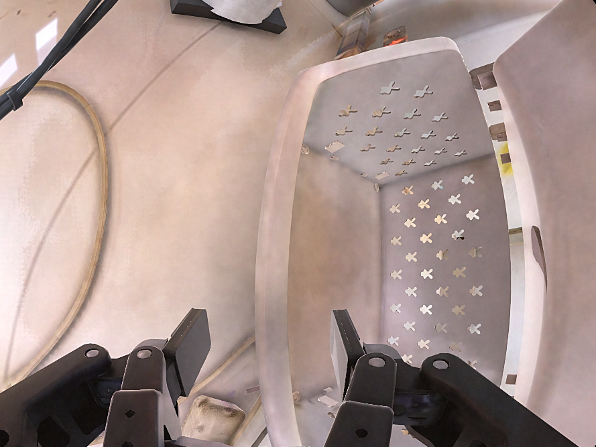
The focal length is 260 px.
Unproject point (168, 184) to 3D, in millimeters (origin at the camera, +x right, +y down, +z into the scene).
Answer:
(-108, -33, 196)

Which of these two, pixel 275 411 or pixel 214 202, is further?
pixel 214 202

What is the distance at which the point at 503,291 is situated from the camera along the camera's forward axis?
25.3 cm

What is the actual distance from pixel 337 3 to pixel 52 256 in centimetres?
69.1

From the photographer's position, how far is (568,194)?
2.85 inches

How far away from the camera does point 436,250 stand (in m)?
0.331

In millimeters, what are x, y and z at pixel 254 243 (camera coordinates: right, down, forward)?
(-42, 20, 250)

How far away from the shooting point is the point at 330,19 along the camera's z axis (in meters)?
0.441

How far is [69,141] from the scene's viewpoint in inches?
5.39

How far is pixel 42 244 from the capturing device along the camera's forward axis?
0.119 metres

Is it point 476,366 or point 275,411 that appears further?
point 476,366

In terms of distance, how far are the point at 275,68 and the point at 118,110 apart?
214 mm

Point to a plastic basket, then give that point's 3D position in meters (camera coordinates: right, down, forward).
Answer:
[349, 251], at (0.067, 0.036, 0.329)

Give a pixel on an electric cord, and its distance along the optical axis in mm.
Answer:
(69, 321), 122 mm

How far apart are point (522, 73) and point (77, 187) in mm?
311

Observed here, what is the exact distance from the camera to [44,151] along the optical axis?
12.2cm

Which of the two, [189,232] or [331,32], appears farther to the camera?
[331,32]

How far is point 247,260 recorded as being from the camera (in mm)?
242

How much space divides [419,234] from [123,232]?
14.29 inches
